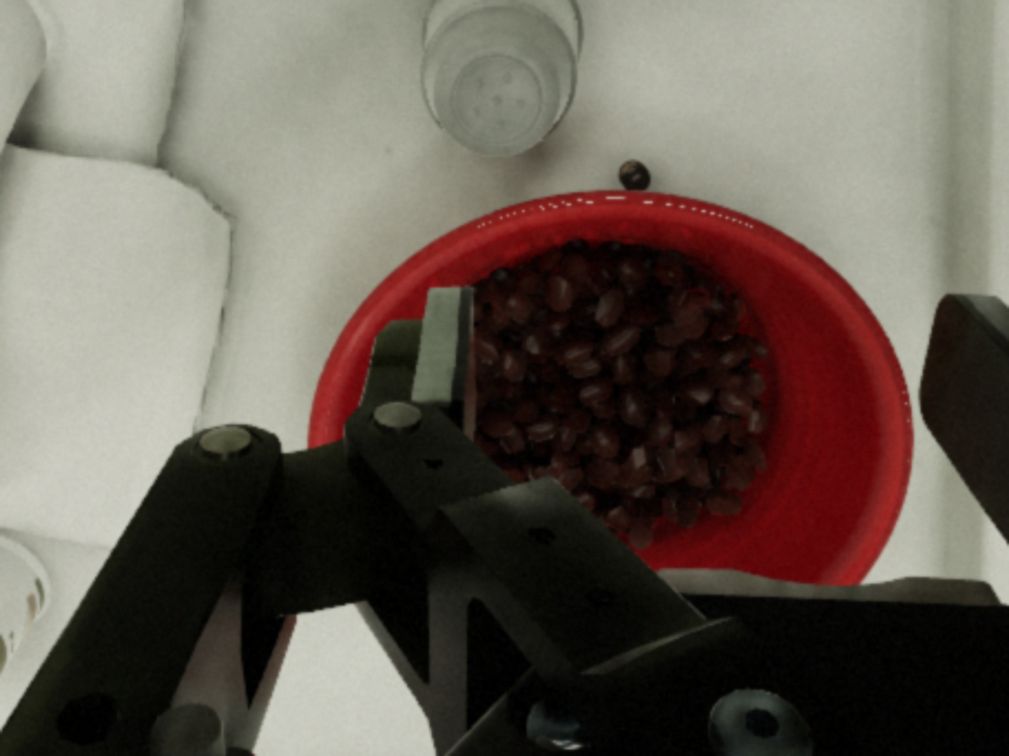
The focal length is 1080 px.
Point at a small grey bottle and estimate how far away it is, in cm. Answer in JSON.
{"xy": [516, 85], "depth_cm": 23.6}
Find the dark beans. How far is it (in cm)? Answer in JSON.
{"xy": [622, 379], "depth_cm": 32.6}
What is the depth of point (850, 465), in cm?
30.0
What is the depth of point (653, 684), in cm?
7.5
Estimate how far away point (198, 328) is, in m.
0.340
